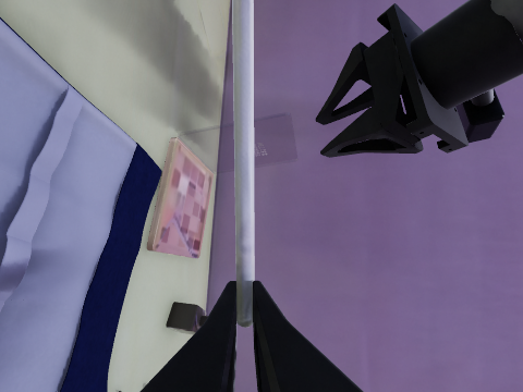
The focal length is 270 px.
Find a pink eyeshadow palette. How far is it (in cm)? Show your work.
Location: (217, 142)
Edges: (179, 255), (207, 127)
Apparent size = √((207 - 179)² + (255 - 127)²) = 131 px
Actual size ≈ 13.8 cm
Depth = focal length × actual size / apparent size = 270 × 13.8 / 131 = 28.4 cm
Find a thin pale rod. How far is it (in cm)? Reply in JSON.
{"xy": [243, 20], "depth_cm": 9.1}
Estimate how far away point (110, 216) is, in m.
0.191
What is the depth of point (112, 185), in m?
0.193
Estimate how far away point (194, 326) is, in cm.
27.4
